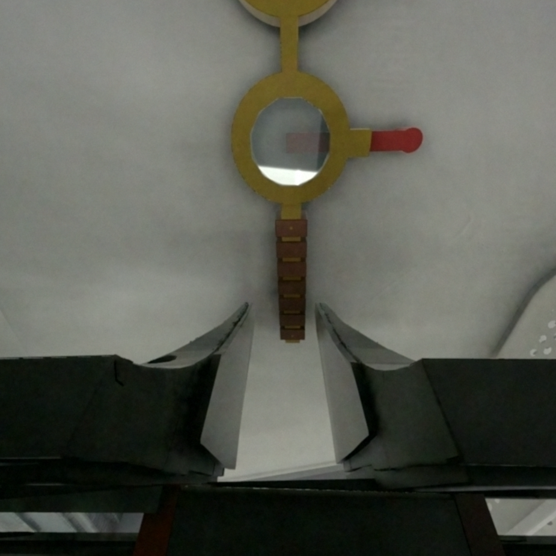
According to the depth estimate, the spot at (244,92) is 109 mm from the camera.
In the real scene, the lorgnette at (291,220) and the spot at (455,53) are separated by 101 mm, point to point.
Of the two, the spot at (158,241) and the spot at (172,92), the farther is the spot at (158,241).
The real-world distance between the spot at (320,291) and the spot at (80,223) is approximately 130 mm.
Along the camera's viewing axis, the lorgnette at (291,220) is 122 mm out.
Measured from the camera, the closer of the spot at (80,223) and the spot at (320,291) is the spot at (80,223).
